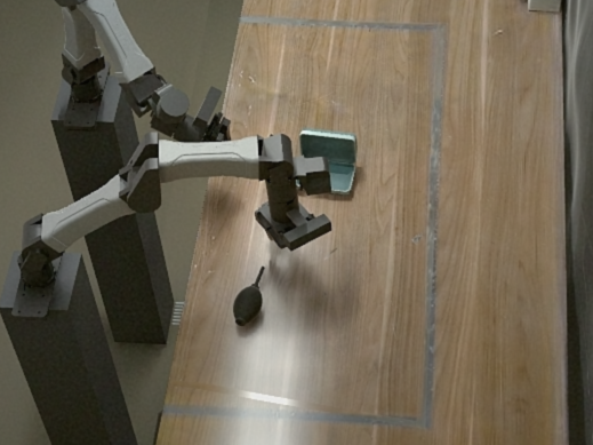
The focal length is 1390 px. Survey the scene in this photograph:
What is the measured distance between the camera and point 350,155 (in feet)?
9.443

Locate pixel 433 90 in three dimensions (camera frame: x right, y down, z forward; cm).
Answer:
(30.0, -28.7, 302.4)

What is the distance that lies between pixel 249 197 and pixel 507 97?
61.1 cm

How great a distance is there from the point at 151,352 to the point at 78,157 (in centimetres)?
75.2

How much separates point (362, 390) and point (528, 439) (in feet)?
1.030

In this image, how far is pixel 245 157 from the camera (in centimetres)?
249.5

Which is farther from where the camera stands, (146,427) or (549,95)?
(146,427)

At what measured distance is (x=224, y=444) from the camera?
2505mm

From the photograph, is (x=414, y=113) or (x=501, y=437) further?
(x=414, y=113)

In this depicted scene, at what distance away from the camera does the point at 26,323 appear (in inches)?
108.88

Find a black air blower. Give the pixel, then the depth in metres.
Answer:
(247, 298), 2.640 metres

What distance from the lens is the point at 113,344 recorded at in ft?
12.179

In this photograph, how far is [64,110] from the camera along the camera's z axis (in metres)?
3.056

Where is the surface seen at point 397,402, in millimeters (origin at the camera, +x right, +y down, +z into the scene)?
(184, 328, 2538)

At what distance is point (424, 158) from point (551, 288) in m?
0.414

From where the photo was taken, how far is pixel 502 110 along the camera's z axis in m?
2.976

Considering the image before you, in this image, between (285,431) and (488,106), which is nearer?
(285,431)

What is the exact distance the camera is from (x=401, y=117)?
9.780ft
